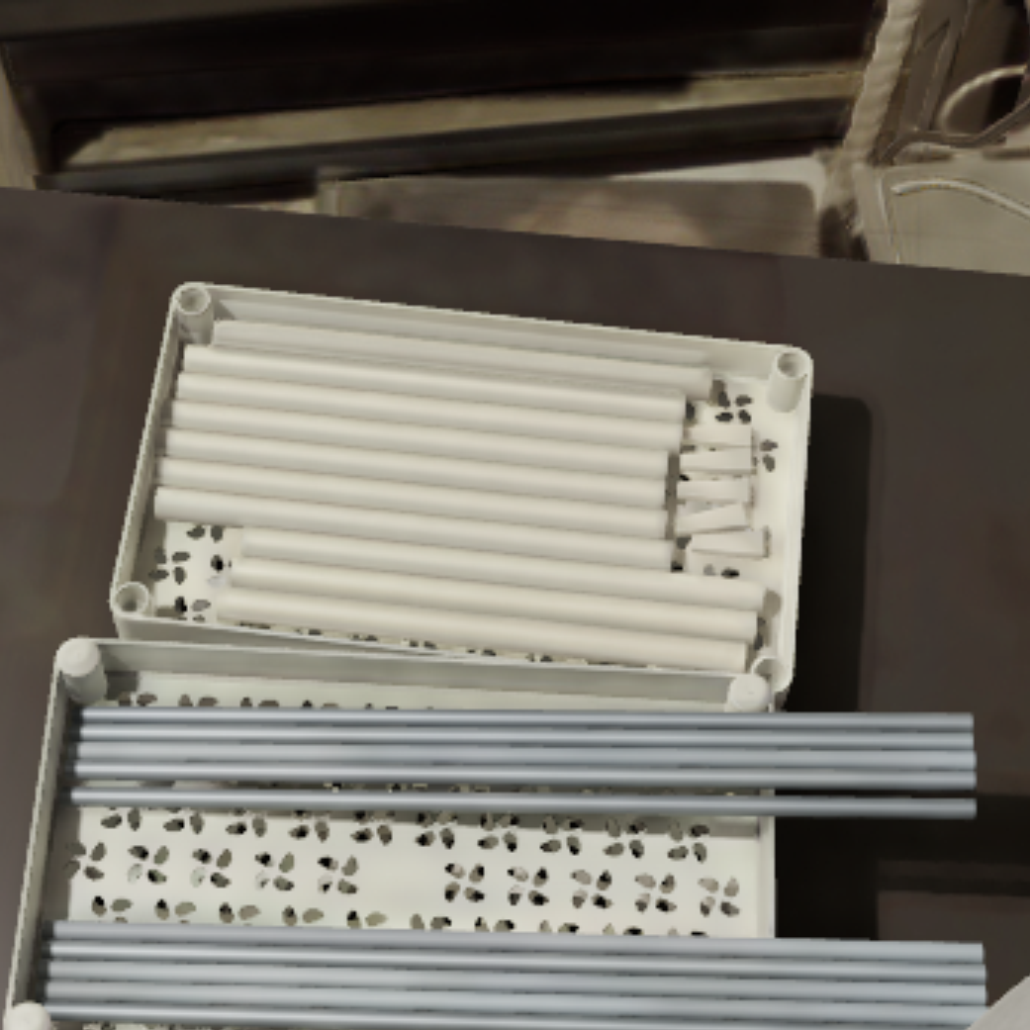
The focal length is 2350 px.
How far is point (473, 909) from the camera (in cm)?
100.0
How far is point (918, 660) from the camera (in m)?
1.130
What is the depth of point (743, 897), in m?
1.003
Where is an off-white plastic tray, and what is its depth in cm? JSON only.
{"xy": [161, 666], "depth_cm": 104.1}
